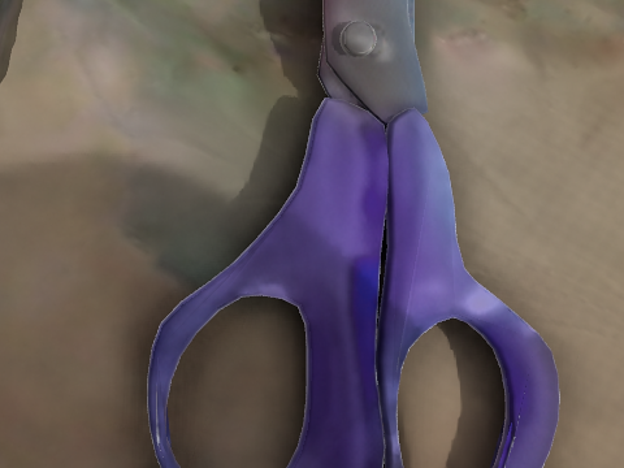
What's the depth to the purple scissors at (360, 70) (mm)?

134 millimeters

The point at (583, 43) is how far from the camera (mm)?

140 millimeters

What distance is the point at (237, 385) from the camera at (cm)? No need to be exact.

14 centimeters

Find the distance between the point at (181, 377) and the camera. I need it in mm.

139 millimeters

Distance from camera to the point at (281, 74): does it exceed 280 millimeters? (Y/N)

N

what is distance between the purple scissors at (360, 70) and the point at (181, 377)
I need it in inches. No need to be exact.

2 inches

